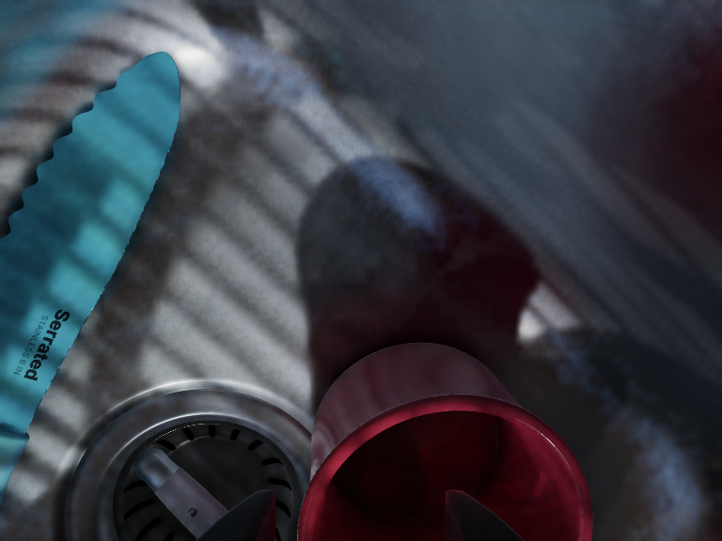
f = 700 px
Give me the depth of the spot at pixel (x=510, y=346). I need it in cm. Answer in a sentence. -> I'd say 28.9 cm.
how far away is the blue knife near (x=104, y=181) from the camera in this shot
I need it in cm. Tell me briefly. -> Close to 25.1 cm.
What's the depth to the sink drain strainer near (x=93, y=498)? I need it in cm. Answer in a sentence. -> It's 28.6 cm away.
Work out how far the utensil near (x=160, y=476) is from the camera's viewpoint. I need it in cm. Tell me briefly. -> Estimated at 29.0 cm.
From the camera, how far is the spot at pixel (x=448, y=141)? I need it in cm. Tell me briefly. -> Looks like 24.3 cm.
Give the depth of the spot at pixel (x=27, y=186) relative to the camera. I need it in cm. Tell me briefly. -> 25.2 cm or so.
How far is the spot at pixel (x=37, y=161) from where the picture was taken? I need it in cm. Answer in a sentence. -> That's 25.0 cm.
